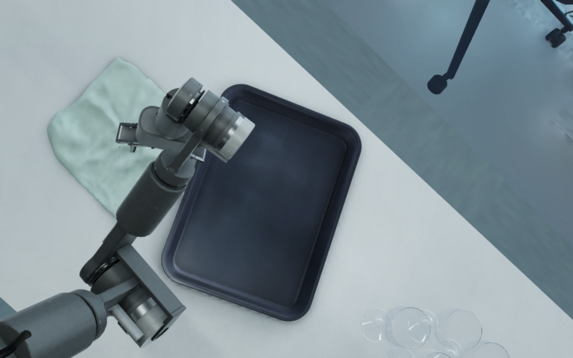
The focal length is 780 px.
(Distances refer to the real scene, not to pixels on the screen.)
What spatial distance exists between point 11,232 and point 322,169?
1.976ft

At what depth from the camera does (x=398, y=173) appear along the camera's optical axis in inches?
62.78

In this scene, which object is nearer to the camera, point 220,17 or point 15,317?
point 15,317

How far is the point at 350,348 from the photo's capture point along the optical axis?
152.0cm

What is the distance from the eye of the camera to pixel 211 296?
4.858 feet

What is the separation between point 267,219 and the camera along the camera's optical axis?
1522 mm

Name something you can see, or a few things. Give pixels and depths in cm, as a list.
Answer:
- clear wine glass (410, 328): 143.1 cm

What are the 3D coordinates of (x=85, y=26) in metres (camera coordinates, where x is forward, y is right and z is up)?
(1.509, -0.390, 0.295)

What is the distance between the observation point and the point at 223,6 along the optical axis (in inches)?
61.88

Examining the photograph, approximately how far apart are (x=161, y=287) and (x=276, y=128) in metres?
0.532

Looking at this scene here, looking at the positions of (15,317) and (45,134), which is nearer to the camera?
(15,317)

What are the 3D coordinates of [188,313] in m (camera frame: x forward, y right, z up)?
(1.467, -0.185, -0.254)

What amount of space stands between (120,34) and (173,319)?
653mm

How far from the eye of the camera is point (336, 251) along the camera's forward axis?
1.544m

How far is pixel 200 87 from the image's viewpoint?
0.964m

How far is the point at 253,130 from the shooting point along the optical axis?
1543 millimetres

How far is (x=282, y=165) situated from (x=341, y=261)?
0.731 feet

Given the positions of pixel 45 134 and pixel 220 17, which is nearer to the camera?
pixel 45 134
